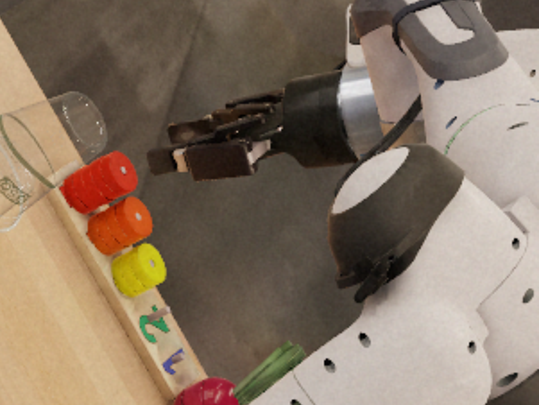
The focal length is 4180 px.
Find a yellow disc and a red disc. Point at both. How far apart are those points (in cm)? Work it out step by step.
Yellow disc: at (147, 271), depth ≈ 353.2 cm
Red disc: at (126, 181), depth ≈ 352.6 cm
Offset in the image plane ≈ 7.8 cm
Depth offset = 353.2 - 352.6 = 0.6 cm
Total distance = √(offset in the image plane² + depth offset²) = √(7.8² + 0.6²) = 7.8 cm
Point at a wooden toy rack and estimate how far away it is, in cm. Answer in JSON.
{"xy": [179, 373], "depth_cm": 356.3}
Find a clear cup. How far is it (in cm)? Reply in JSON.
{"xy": [22, 140], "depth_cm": 321.4}
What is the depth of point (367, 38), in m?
3.219
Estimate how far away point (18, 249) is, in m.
3.476
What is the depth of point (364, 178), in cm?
284.4
